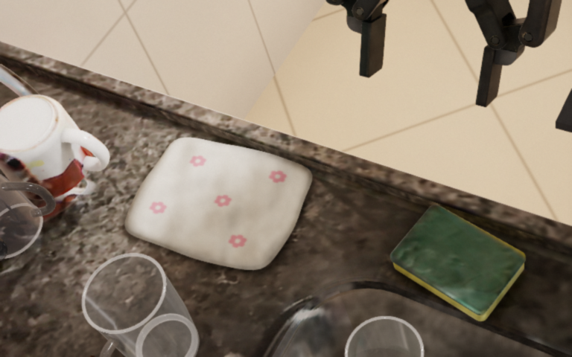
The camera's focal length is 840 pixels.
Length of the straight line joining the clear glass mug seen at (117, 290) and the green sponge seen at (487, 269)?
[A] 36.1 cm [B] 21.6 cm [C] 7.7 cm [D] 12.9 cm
A
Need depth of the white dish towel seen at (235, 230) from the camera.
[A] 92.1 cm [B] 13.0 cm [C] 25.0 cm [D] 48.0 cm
A
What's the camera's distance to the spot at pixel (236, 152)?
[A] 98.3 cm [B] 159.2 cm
A
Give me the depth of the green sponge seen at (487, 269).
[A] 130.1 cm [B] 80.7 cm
B
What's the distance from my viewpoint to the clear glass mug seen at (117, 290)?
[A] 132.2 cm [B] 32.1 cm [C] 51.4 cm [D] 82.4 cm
D
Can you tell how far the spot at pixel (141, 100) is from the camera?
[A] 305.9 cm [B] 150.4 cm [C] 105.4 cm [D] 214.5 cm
C
